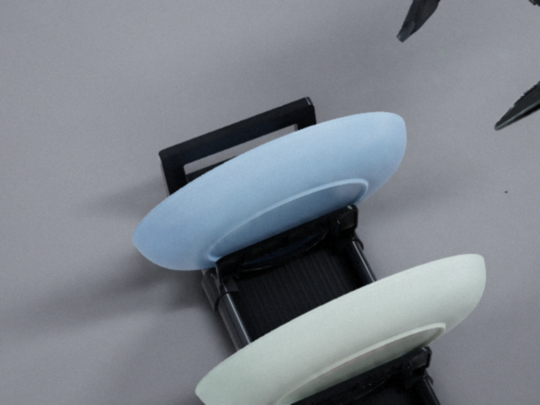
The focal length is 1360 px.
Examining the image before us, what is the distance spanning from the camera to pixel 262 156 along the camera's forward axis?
0.81 meters

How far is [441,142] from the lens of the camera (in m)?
1.04

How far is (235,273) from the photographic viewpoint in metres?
0.94

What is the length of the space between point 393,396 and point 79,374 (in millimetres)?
221

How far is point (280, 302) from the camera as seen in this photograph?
0.97 meters

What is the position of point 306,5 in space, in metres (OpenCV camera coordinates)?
(0.030, -0.162, 1.119)

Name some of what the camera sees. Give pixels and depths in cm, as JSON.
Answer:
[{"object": "blue plate", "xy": [331, 164], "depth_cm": 83.0}]

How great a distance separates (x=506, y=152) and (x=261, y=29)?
0.739 ft

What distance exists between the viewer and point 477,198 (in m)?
1.02

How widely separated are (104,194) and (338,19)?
0.798ft

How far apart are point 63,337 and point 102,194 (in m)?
0.12

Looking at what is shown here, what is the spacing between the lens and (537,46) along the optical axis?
1.08m

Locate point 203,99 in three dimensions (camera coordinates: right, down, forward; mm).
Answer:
(-52, -82, 1077)

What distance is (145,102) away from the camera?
1078 mm

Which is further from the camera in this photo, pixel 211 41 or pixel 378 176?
pixel 211 41

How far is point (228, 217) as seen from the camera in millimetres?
833

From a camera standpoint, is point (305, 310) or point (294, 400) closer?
point (294, 400)

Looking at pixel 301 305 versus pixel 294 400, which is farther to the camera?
pixel 301 305
